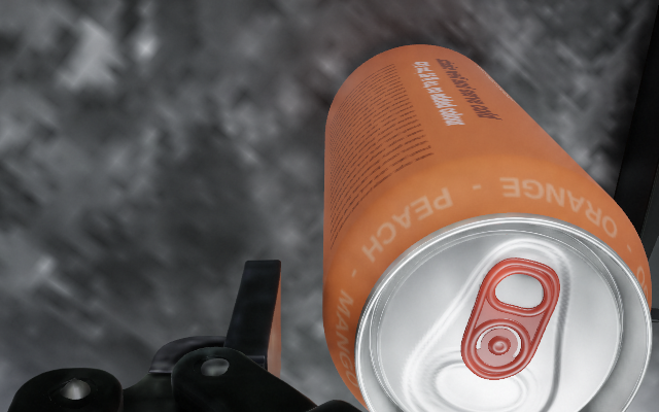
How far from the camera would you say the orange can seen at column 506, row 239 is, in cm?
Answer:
about 13.7 centimeters
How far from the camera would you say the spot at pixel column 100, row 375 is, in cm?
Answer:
about 10.9 centimeters
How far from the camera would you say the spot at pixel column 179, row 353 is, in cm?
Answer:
about 12.5 centimeters
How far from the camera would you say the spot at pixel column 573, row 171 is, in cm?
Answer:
about 14.5 centimeters
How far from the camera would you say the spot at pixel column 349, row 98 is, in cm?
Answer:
about 24.1 centimeters
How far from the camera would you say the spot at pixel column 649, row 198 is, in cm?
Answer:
about 26.6 centimeters
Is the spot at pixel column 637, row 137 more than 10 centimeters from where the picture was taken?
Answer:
yep
